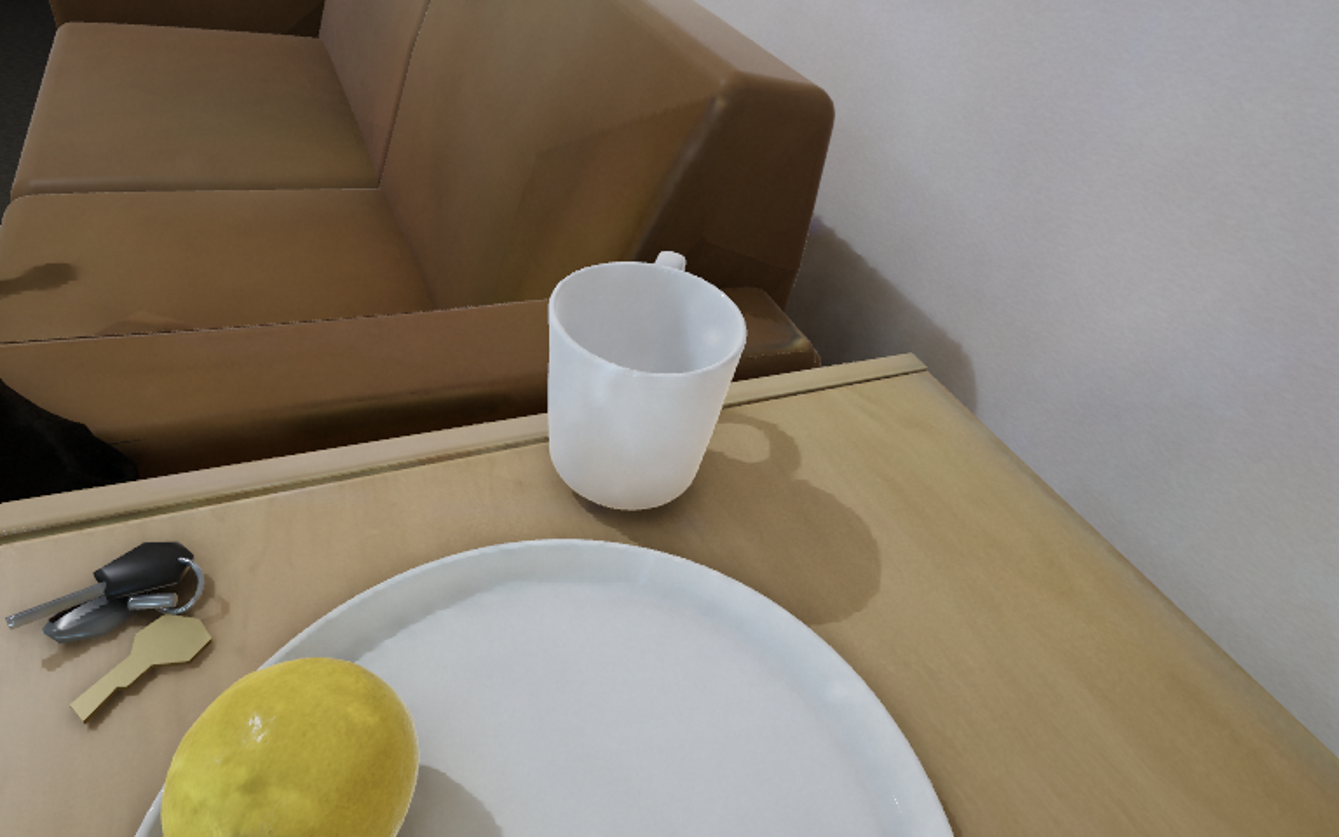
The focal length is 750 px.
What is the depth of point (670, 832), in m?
0.265
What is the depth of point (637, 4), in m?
0.670
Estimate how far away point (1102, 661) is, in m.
0.366
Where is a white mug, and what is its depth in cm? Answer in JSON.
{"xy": [619, 394], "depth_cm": 31.6}
